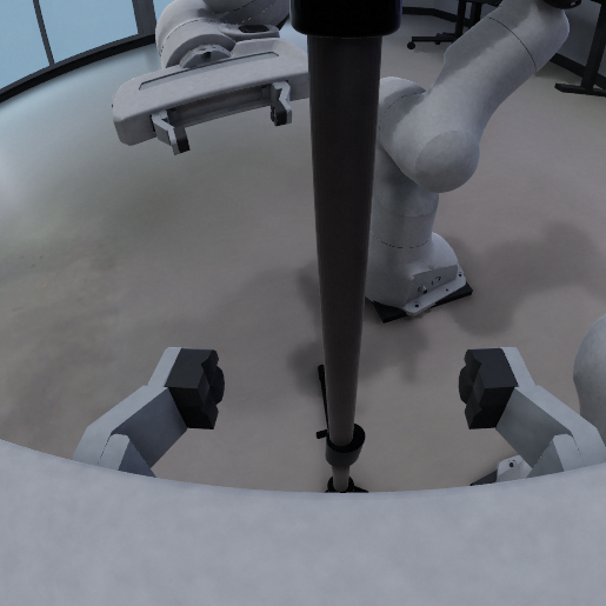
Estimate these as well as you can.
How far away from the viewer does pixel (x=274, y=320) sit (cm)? roughly 72.0 cm
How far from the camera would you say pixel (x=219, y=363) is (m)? roughly 0.669 m
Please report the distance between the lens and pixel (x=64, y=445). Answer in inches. roughly 22.6 in
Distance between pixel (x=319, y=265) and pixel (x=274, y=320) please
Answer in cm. roughly 57.8 cm
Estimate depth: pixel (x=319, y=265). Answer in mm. roughly 147 mm
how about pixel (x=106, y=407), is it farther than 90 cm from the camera no
